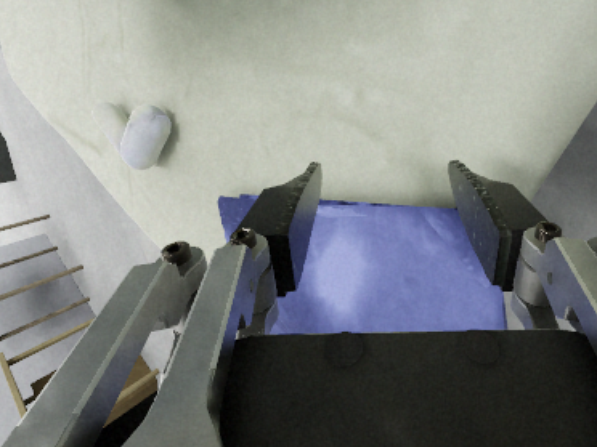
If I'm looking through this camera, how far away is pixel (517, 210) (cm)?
7.6 centimetres
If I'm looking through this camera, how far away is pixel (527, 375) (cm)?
4.2 centimetres
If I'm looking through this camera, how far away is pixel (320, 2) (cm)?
19.1 centimetres
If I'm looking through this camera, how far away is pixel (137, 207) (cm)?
61.1 centimetres
